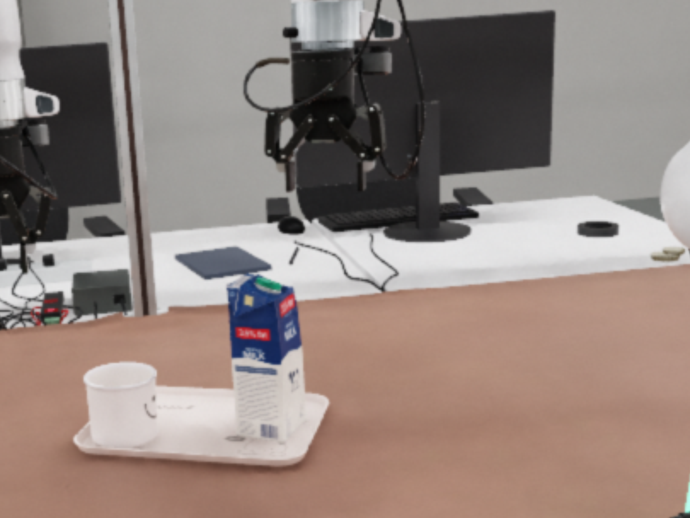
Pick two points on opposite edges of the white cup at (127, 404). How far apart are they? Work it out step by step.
Real span ≈ 8.7 cm
Edges: (88, 406), (156, 404)
Span in the image = √((156 − 88)² + (406 − 404)²) = 68 px
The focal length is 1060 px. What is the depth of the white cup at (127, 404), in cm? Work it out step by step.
Distance from the camera = focal length × real span ÷ span in the image = 1060 × 8.7 ÷ 68 = 135.6 cm
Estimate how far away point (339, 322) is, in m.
1.824
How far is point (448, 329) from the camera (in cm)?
175.0
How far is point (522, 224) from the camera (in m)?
2.479
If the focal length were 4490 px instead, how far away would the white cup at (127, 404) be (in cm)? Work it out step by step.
Distance from the camera = focal length × real span ÷ span in the image = 4490 × 8.7 ÷ 68 = 574.5 cm
